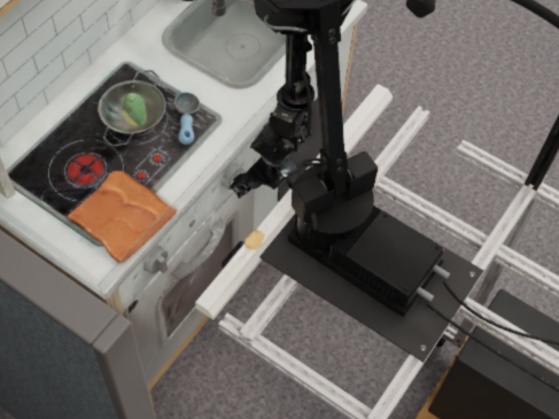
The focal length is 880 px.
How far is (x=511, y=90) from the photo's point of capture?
219.8 centimetres

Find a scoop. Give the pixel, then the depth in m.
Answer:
(187, 100), 1.314 m

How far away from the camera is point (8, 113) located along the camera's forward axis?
1242mm

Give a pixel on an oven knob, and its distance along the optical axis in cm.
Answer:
(160,256), 123.2 cm

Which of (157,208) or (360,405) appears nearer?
(360,405)

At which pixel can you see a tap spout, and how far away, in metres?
(220, 8), 1.312 metres

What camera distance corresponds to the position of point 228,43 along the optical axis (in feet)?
4.85

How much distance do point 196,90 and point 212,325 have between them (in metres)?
0.65

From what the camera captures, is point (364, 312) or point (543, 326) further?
point (543, 326)

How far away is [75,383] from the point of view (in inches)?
42.10

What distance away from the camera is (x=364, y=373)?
178.7cm

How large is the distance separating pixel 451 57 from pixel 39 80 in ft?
4.18

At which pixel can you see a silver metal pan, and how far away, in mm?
(117, 122), 1294 mm

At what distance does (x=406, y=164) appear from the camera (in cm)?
206.6

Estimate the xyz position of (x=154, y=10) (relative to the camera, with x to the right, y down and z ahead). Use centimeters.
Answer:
(-20.5, -32.5, 142.5)

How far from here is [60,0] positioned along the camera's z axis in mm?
1210

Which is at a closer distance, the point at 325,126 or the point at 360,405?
the point at 325,126

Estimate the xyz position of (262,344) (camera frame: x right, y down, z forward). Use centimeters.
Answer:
(-2.3, 17.8, 114.8)

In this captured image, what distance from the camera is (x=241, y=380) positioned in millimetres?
1768

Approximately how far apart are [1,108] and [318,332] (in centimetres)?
86.7

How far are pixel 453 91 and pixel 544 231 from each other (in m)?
0.43
